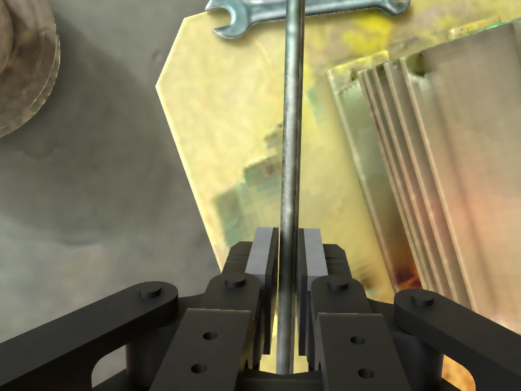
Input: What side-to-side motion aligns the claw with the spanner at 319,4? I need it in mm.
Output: right by 14 millimetres
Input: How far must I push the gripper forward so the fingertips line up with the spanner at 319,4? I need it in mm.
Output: 102 millimetres
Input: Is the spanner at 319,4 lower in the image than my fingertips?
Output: no
